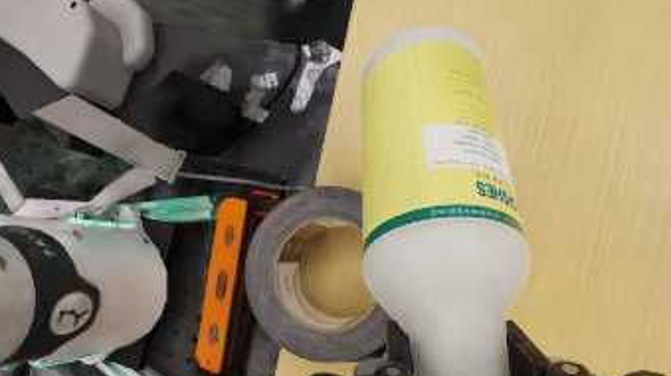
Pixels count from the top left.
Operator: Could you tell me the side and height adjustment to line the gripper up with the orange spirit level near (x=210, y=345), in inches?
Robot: 8.0 inches left / 5.3 inches down.
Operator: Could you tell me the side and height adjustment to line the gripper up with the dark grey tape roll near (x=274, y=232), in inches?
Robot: 4.0 inches left / 0.7 inches up.
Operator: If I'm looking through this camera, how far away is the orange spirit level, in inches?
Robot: ~17.6 inches.
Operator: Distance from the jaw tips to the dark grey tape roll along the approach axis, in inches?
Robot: ~5.4 inches.
